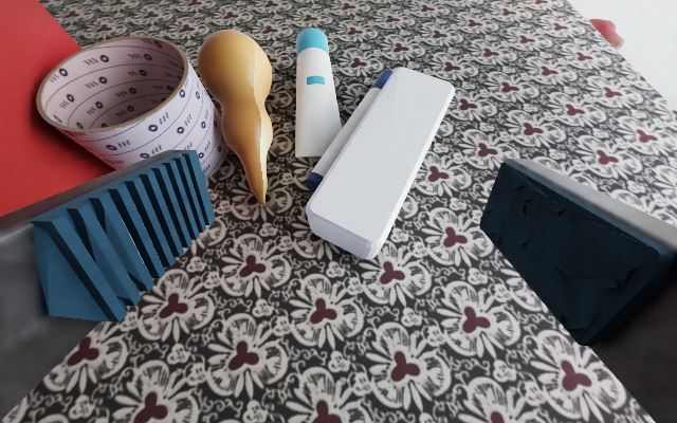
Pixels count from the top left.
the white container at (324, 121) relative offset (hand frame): left by 1.8 cm, then up by 0.1 cm, then forward by 12.4 cm
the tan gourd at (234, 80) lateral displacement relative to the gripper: left by 7.7 cm
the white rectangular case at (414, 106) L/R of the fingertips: right
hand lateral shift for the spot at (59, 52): left by 18.9 cm
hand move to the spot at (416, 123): right by 4.5 cm, then up by 0.4 cm, then forward by 10.0 cm
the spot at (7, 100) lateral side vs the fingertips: left
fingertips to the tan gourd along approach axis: 11.3 cm
